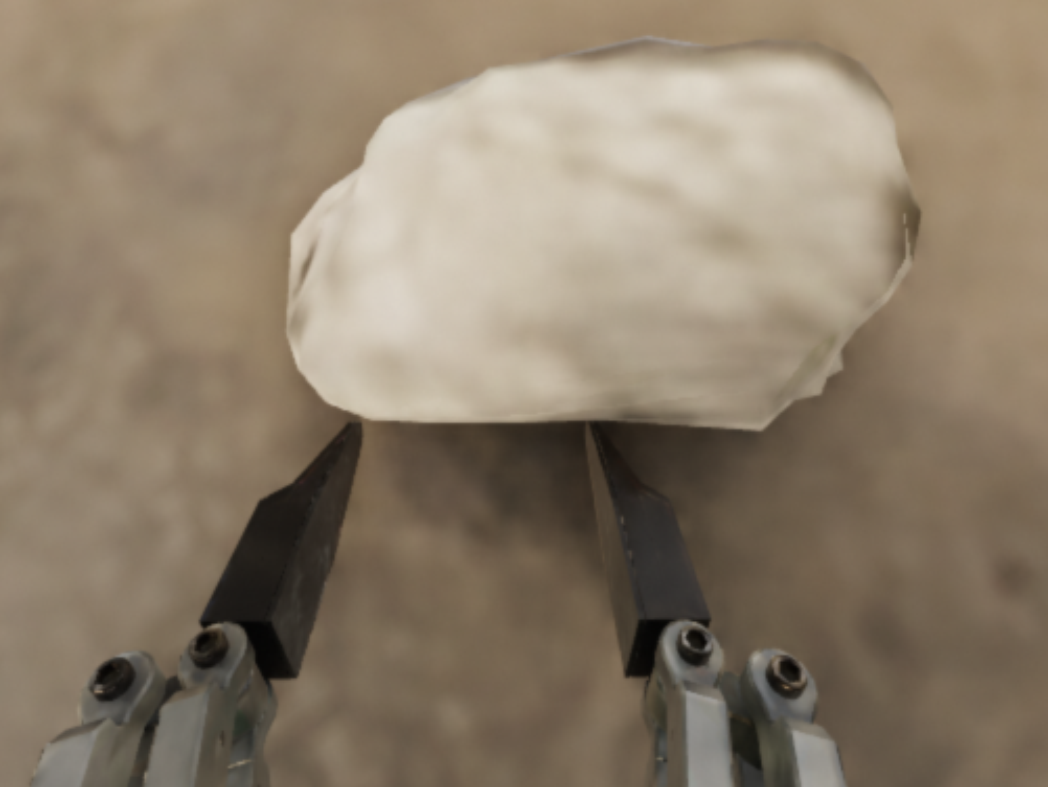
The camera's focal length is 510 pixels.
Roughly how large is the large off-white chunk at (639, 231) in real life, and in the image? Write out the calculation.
Actual size ~ 15.2 cm
Endpoints: (301, 223), (916, 238)
Size in the image = sqrt((916 - 301)**2 + (238 - 223)**2) = 615 px
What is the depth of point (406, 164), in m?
0.13
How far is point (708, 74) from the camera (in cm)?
12.4
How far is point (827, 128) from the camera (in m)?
0.12
